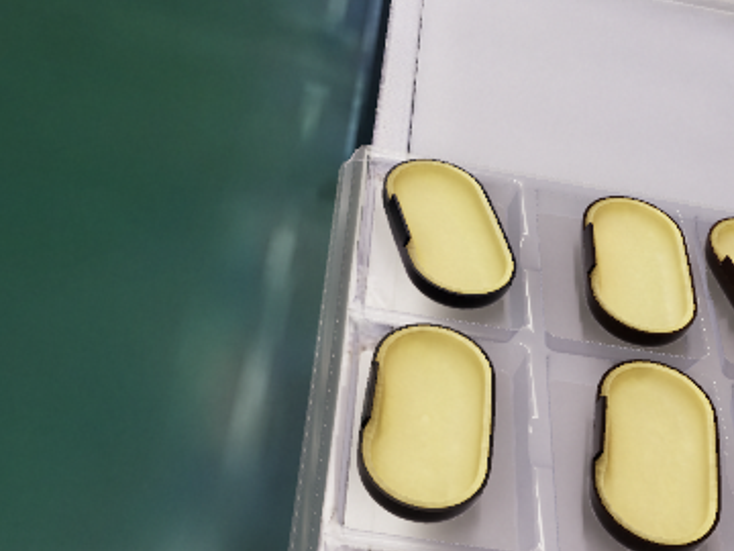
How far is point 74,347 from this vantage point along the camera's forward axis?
0.45 m

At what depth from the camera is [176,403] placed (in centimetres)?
43.6

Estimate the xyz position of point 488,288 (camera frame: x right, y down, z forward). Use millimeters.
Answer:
(47, 5, 479)

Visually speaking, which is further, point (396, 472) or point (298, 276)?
point (298, 276)

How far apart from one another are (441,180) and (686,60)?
0.684ft

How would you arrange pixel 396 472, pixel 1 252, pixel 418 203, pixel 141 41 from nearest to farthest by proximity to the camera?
pixel 396 472 < pixel 1 252 < pixel 418 203 < pixel 141 41

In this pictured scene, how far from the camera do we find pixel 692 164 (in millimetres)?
594

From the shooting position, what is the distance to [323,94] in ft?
1.93

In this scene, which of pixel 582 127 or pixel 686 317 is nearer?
pixel 686 317

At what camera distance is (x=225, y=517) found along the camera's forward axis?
40.5 centimetres

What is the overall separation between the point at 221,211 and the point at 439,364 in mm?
120

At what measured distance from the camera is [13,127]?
533 mm

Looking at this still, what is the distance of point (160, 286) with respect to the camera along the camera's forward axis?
1.564 ft

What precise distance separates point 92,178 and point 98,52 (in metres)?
0.09

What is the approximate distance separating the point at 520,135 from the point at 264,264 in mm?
159

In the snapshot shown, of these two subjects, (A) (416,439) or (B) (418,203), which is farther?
(B) (418,203)

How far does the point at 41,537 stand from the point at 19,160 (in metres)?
0.19

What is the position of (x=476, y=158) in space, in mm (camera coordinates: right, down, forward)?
(50, -54, 568)

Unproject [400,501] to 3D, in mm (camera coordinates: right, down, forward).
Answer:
(11, 72, 397)

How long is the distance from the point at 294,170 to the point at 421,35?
13.8 cm

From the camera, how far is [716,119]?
2.058ft

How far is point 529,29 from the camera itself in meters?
0.66

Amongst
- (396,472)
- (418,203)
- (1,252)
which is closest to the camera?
(396,472)
